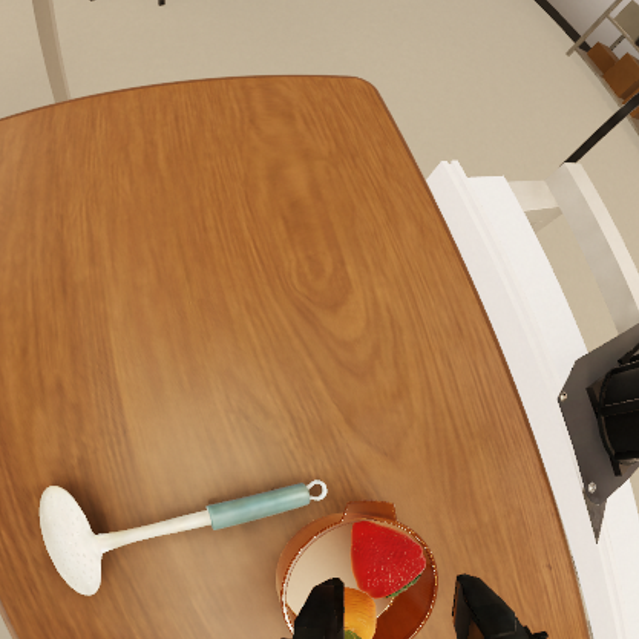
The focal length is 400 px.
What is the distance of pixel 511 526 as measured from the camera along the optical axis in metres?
0.240

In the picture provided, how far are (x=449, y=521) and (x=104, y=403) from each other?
22.5cm

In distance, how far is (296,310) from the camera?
25.3 centimetres

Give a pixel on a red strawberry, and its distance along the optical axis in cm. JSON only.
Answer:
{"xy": [376, 549], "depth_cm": 17.6}

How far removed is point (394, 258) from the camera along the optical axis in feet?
0.934

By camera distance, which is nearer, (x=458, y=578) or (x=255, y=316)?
(x=458, y=578)

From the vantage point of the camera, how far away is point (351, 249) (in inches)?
10.93

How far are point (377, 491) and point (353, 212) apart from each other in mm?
194

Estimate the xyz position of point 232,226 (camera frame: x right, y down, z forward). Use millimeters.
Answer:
(-59, -62, 260)

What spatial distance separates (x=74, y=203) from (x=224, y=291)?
0.420 feet

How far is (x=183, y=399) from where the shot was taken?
21.8 centimetres

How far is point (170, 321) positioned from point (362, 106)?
25.3cm

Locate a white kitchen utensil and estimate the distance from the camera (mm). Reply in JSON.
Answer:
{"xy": [80, 546], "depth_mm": 149}

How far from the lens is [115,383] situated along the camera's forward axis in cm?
21.0

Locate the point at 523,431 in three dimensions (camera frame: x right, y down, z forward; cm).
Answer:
(15.2, 8.5, 26.7)

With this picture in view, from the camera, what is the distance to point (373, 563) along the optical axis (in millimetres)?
171

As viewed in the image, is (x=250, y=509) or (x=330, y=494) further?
(x=330, y=494)

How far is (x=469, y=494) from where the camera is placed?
0.791ft

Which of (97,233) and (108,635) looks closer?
(108,635)
